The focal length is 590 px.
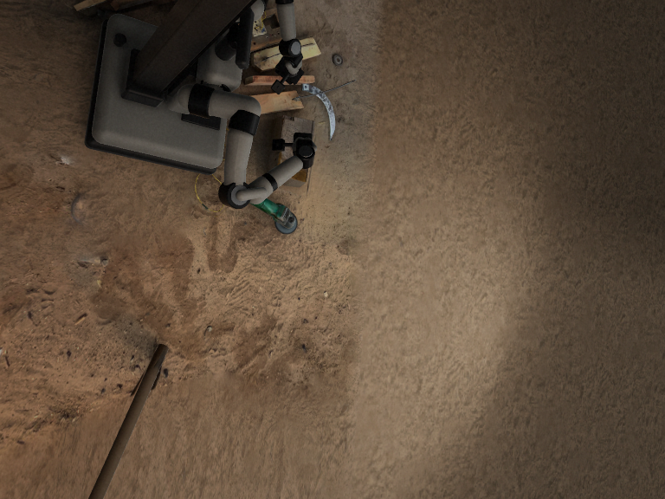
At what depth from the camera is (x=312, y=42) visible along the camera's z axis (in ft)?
8.883

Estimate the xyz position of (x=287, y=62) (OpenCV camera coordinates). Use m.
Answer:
(-0.163, -0.684, 2.168)

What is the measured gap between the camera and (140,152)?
2.168m

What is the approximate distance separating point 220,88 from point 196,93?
0.079 meters

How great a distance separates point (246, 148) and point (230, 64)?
0.866 ft

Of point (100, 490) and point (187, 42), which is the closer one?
point (187, 42)

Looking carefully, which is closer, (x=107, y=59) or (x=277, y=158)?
(x=107, y=59)

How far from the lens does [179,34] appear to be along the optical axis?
162.3 cm

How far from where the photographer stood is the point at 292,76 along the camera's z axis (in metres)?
2.279

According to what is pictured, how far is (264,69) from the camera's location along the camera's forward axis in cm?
256.4

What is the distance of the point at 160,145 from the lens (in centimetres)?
212.3

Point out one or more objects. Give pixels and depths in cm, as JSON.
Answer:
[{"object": "pale board", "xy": [274, 104], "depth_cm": 258.3}, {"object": "green angle grinder", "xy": [285, 217], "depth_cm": 249.4}]

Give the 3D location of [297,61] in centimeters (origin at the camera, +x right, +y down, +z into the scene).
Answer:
(-12.8, -68.9, 216.7)

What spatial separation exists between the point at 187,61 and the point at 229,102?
17.7 centimetres

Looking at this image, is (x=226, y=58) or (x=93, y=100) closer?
(x=226, y=58)

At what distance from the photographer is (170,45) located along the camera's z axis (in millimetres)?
1694

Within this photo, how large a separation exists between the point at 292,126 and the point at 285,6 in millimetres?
588

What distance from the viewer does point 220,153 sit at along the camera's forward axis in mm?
2248
